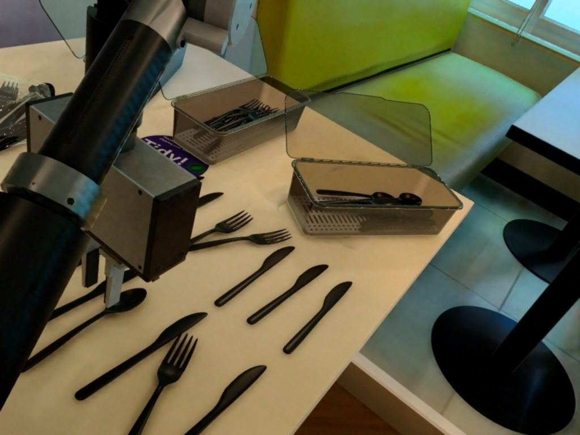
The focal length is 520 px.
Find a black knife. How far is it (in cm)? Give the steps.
Position in the image: (119, 370)
Endpoints: (75, 397), (202, 312)
Span in the image = √((202 − 75)² + (397 − 312)²) = 153 px
Real span ≈ 15.4 cm
Depth = focal length × real span ÷ span in the image = 520 × 15.4 ÷ 153 = 52.3 cm
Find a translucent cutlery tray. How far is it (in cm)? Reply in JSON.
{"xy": [378, 141], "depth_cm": 82.2}
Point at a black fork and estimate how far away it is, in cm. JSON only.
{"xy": [257, 239], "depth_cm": 69.2}
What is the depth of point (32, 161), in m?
0.246
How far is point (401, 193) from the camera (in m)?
0.859
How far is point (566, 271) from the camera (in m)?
1.305
